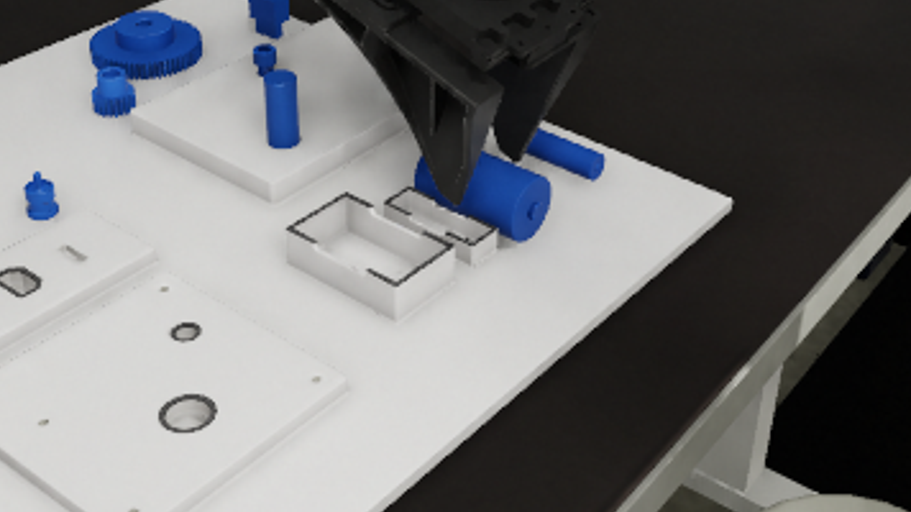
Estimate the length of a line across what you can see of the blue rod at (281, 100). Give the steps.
Actual size ≈ 3.9 cm
Edge pixels: (281, 69), (281, 147)
Size in the image = 147 − 69 = 78 px
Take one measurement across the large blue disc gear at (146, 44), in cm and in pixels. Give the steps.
Actual size ≈ 6.2 cm
Edge pixels: (90, 44), (202, 44)
Size in the image = 202 − 90 = 112 px
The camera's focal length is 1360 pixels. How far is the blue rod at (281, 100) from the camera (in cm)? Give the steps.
Distance = focal length × actual size ÷ size in the image = 1360 × 3.9 ÷ 78 = 68.0 cm
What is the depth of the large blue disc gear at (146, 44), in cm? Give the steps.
Distance = focal length × actual size ÷ size in the image = 1360 × 6.2 ÷ 112 = 75.3 cm
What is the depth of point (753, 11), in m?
0.884
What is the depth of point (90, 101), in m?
0.735
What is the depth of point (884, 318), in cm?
198.9
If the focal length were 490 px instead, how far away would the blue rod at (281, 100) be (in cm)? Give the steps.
Distance = focal length × actual size ÷ size in the image = 490 × 3.9 ÷ 78 = 24.5 cm
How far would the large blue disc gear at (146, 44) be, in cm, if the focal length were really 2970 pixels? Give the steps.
Distance = focal length × actual size ÷ size in the image = 2970 × 6.2 ÷ 112 = 164.4 cm
